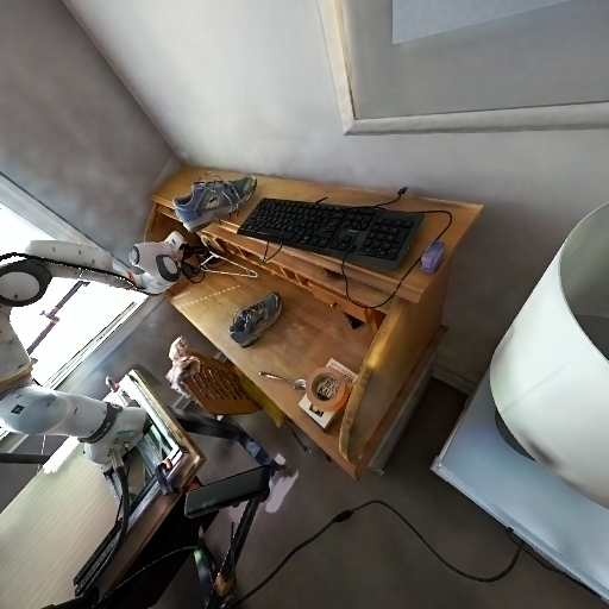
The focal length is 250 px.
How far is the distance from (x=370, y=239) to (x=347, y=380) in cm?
44.1

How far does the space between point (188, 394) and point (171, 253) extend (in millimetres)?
564

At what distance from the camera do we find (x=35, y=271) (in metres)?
0.606

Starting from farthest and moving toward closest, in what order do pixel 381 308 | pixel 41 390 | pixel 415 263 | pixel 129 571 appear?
1. pixel 129 571
2. pixel 41 390
3. pixel 381 308
4. pixel 415 263

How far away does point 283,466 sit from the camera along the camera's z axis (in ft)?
4.358

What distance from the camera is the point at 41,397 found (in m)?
0.625

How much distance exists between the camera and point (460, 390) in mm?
1285

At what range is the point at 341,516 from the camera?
116.2 cm

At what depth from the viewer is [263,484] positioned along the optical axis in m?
0.433

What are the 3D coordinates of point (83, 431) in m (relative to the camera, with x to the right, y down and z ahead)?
(-0.676, 0.388, 0.759)

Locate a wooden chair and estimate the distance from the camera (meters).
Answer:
(227, 401), 1.008 meters

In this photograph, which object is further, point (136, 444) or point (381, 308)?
point (136, 444)

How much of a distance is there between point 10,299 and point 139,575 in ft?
2.956

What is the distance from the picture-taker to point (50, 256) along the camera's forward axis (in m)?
0.658

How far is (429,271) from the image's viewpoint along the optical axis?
416 millimetres

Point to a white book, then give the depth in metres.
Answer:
(325,418), 0.708 metres

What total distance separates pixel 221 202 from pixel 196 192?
0.231ft

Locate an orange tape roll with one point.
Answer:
(313, 382)

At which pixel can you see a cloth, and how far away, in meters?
(181, 364), 0.947 meters

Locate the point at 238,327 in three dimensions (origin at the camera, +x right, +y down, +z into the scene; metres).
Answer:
(-0.265, 0.093, 0.994)

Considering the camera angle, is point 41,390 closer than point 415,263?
No
